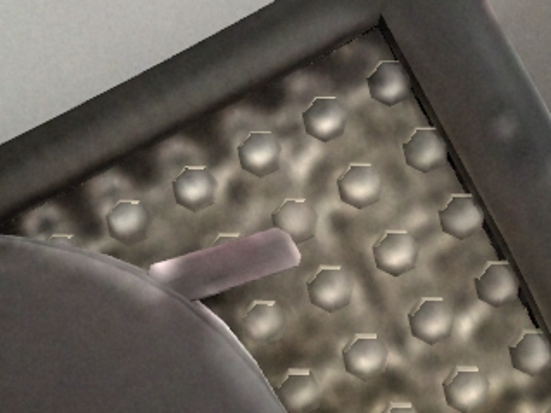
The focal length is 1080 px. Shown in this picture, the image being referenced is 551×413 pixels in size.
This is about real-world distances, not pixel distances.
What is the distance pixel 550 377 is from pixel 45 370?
5.2cm

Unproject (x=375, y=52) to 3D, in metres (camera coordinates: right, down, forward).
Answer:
(0.011, -0.016, 0.115)

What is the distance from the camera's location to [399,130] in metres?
0.114

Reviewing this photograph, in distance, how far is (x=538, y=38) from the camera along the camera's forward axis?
17.2 cm

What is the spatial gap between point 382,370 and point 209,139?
0.030 m

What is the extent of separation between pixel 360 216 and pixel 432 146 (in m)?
0.011

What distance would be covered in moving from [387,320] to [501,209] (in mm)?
17

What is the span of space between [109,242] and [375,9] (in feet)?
0.122

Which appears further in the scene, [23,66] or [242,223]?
[23,66]

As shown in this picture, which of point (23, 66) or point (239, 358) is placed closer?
point (239, 358)

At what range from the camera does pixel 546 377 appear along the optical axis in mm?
114

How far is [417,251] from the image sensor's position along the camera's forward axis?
0.113 metres

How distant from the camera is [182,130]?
0.373 feet

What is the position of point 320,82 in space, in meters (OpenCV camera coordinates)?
(0.005, -0.013, 0.115)

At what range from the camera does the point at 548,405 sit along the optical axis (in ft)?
0.375

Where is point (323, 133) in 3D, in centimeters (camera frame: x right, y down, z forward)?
(0.5, -0.8, 11.3)

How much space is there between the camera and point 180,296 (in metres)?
0.100

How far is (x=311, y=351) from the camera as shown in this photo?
114 mm

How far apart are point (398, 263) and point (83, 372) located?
1.35 inches

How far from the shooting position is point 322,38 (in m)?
0.111
